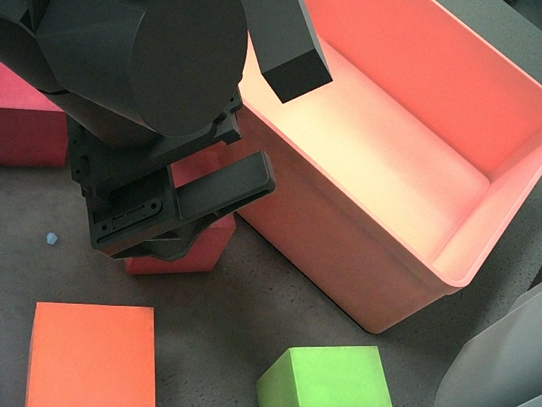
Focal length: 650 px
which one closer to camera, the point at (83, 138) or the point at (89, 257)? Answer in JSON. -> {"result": "point at (83, 138)"}
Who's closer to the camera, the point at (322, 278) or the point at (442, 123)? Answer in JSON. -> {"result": "point at (322, 278)"}
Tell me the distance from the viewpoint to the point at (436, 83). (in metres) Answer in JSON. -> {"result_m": 0.593}
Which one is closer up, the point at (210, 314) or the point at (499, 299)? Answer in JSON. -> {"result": "point at (210, 314)"}
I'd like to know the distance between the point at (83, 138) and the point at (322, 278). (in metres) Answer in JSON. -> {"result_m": 0.200}
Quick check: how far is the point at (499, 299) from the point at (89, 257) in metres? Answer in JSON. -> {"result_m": 0.329}
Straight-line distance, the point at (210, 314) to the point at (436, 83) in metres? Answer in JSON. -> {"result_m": 0.310}
